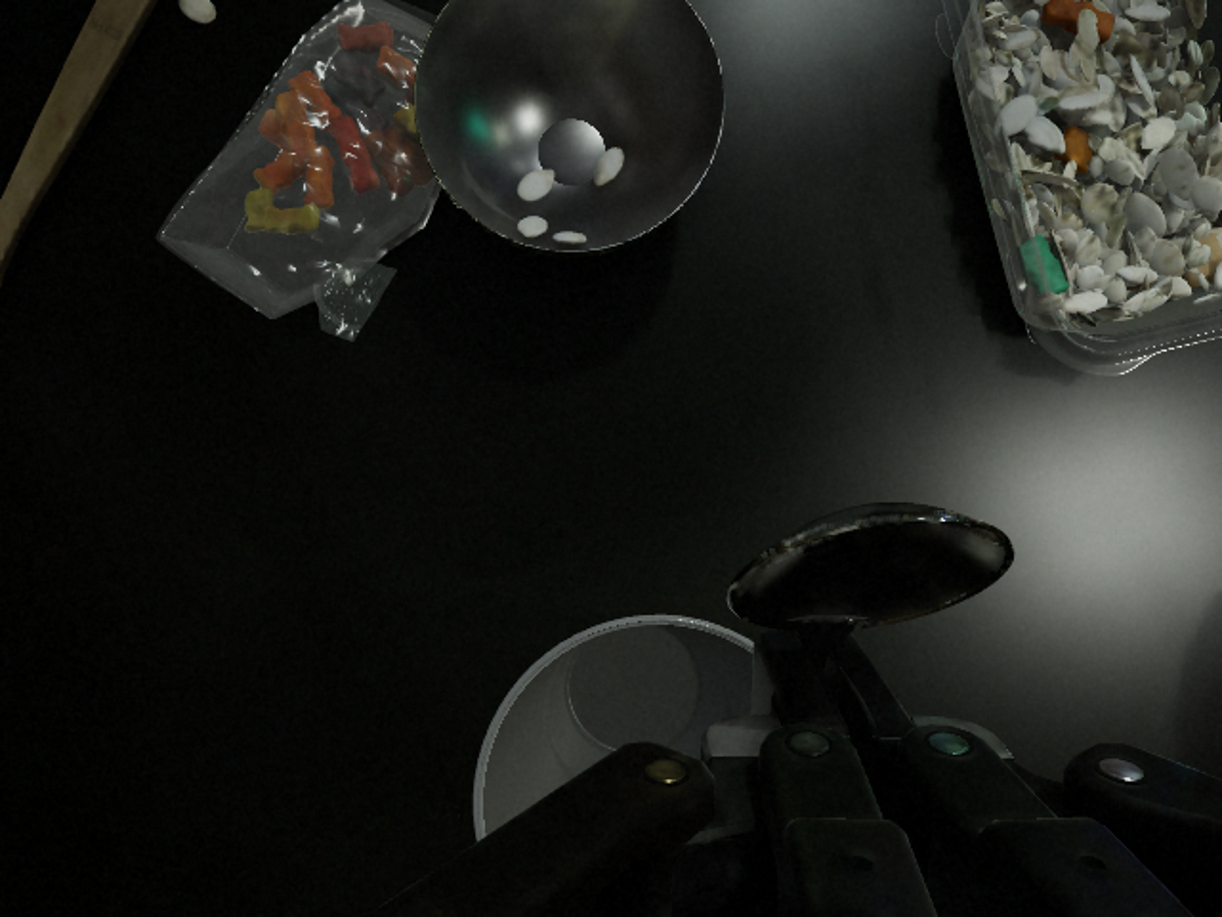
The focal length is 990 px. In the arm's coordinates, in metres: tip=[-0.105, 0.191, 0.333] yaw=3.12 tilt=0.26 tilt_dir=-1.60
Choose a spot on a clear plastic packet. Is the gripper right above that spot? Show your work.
Clear plastic packet: pixel (329, 157)
Where the gripper would land: (666, 573)
Error right in the image: about -0.144 m
Error up in the image: about 0.175 m
Image right, in the arm's axes = (cos(yaw), sin(yaw)) = (cos(3.12), sin(3.12)) = (-1.000, 0.022)
Image up, in the arm's axes = (-sin(yaw), cos(yaw)) = (-0.022, -1.000)
Move = error right * image right + error up * image up = -0.144 * (-1.000, 0.022) + 0.175 * (-0.022, -1.000) = (0.140, -0.178) m
Goal = tip + move = (-0.105, 0.191) + (0.140, -0.178) = (0.035, 0.013) m
Distance to move = sqrt(0.140^2 + (-0.178)^2) = 0.226 m
Lined up (within 0.02 m)? 0.226 >= 0.02, so no
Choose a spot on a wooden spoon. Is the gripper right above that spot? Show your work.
Wooden spoon: pixel (81, 67)
Where the gripper would land: (666, 573)
Error right in the image: about -0.257 m
Error up in the image: about 0.220 m
Image right, in the arm's axes = (cos(yaw), sin(yaw)) = (cos(3.12), sin(3.12)) = (-1.000, 0.022)
Image up, in the arm's axes = (-sin(yaw), cos(yaw)) = (-0.022, -1.000)
Move = error right * image right + error up * image up = -0.257 * (-1.000, 0.022) + 0.220 * (-0.022, -1.000) = (0.252, -0.226) m
Goal = tip + move = (-0.105, 0.191) + (0.252, -0.226) = (0.147, -0.035) m
Distance to move = sqrt(0.252^2 + (-0.226)^2) = 0.338 m
Lined up (within 0.02 m)? 0.338 >= 0.02, so no
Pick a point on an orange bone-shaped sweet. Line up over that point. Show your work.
Orange bone-shaped sweet: pixel (1054, 10)
Where the gripper would land: (666, 573)
Error right in the image: about 0.162 m
Error up in the image: about 0.240 m
Image right, in the arm's axes = (cos(yaw), sin(yaw)) = (cos(3.12), sin(3.12)) = (-1.000, 0.022)
Image up, in the arm's axes = (-sin(yaw), cos(yaw)) = (-0.022, -1.000)
Move = error right * image right + error up * image up = 0.162 * (-1.000, 0.022) + 0.240 * (-0.022, -1.000) = (-0.167, -0.236) m
Goal = tip + move = (-0.105, 0.191) + (-0.167, -0.236) = (-0.272, -0.045) m
Distance to move = sqrt((-0.167)^2 + (-0.236)^2) = 0.289 m
Lined up already (within 0.02 m)? 0.289 >= 0.02, so no
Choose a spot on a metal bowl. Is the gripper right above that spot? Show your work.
Metal bowl: pixel (480, 67)
Where the gripper would land: (666, 573)
Error right in the image: about -0.082 m
Error up in the image: about 0.215 m
Image right, in the arm's axes = (cos(yaw), sin(yaw)) = (cos(3.12), sin(3.12)) = (-1.000, 0.022)
Image up, in the arm's axes = (-sin(yaw), cos(yaw)) = (-0.022, -1.000)
Move = error right * image right + error up * image up = -0.082 * (-1.000, 0.022) + 0.215 * (-0.022, -1.000) = (0.077, -0.217) m
Goal = tip + move = (-0.105, 0.191) + (0.077, -0.217) = (-0.028, -0.026) m
Distance to move = sqrt(0.077^2 + (-0.217)^2) = 0.230 m
Lined up (within 0.02 m)? 0.230 >= 0.02, so no
